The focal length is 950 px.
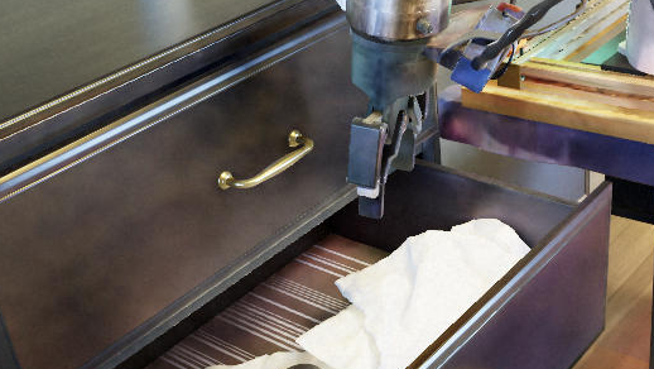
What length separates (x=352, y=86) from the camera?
987 millimetres

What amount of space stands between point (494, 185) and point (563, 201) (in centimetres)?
8.5

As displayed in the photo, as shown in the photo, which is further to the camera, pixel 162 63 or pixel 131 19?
pixel 131 19

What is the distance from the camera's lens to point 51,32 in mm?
879

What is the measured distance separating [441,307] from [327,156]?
0.202 meters

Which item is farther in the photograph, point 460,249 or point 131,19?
point 460,249

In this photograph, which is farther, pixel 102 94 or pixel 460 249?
pixel 460 249

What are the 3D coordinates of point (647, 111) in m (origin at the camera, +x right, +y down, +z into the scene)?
(0.446, -0.101, 1.316)

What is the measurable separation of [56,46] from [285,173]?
244 mm

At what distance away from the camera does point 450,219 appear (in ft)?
3.743

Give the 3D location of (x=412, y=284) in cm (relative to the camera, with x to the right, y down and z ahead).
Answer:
(9.3, 10.9, 103.3)

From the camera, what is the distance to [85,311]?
0.780m

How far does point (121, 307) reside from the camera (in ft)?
2.655

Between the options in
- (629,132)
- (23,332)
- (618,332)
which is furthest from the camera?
(618,332)

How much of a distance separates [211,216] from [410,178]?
355 mm

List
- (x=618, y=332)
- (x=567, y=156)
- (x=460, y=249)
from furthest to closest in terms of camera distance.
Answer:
(x=618, y=332) → (x=567, y=156) → (x=460, y=249)

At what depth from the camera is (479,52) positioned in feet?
2.434

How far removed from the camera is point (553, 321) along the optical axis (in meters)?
0.968

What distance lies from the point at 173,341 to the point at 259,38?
0.418 metres

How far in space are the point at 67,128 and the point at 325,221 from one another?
59.8 centimetres

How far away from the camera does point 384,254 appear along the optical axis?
4.056 feet

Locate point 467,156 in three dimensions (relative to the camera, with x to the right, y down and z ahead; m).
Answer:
(0.321, -0.065, 2.164)

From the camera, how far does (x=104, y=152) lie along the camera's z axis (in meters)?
0.760
